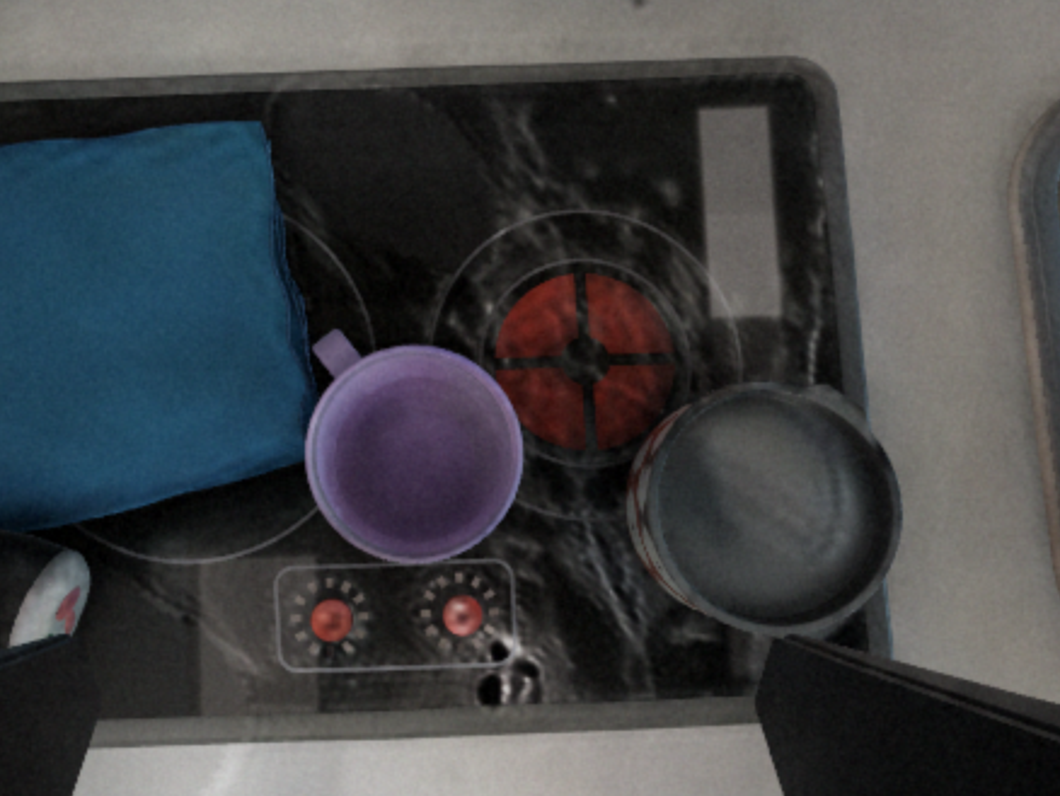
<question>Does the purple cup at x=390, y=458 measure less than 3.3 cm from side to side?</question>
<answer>No.</answer>
